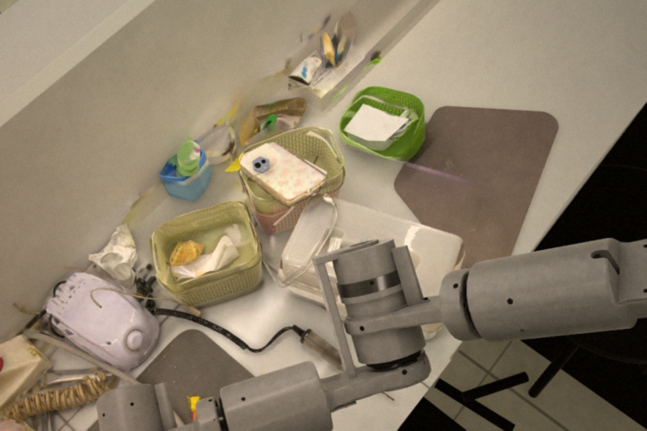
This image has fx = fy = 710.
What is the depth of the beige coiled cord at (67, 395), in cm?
103.2
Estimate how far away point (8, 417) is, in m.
1.063
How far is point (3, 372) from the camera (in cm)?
108.1
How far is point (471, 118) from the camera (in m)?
1.303
